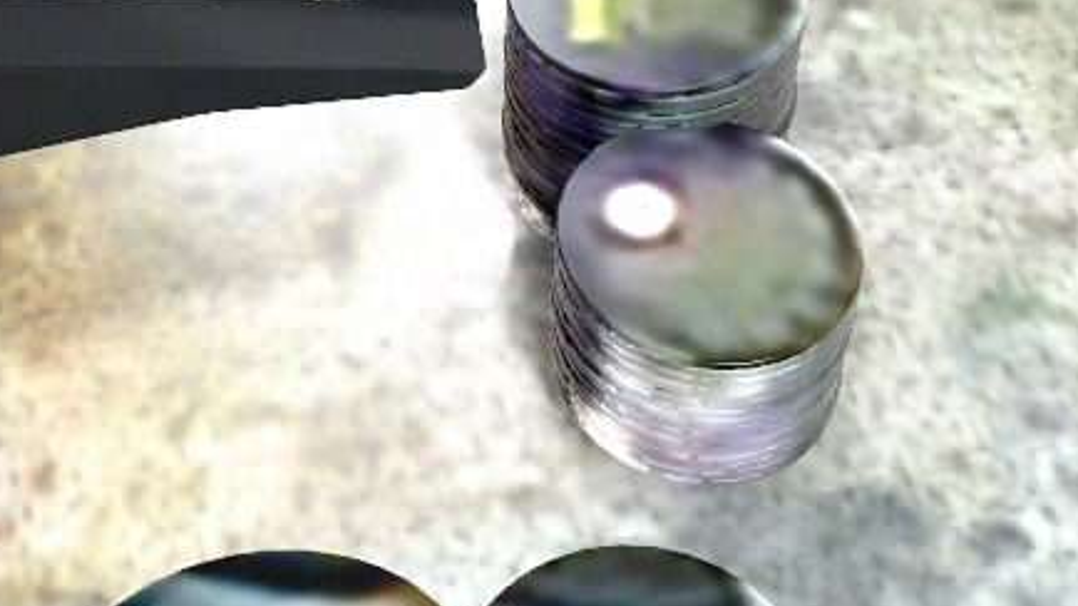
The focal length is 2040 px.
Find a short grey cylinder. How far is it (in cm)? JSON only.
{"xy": [761, 284], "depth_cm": 24.9}
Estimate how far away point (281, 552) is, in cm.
20.8
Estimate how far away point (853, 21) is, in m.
0.313
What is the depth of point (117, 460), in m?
0.267
